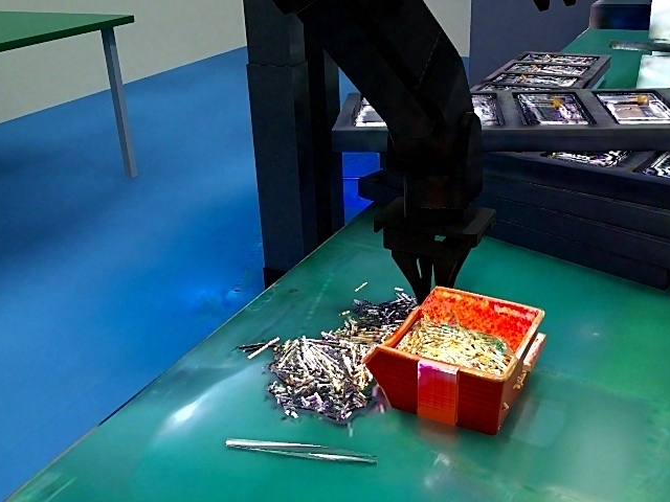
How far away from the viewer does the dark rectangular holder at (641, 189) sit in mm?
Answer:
The dark rectangular holder at (641, 189) has a depth from the camera of 791 mm.
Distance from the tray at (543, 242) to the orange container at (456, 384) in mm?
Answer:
The orange container at (456, 384) and the tray at (543, 242) are 367 mm apart.
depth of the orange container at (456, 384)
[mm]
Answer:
The estimated depth of the orange container at (456, 384) from the camera is 574 mm.
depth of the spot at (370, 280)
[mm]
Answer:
Looking through the camera, the spot at (370, 280) is about 849 mm away.
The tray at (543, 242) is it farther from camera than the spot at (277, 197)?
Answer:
no
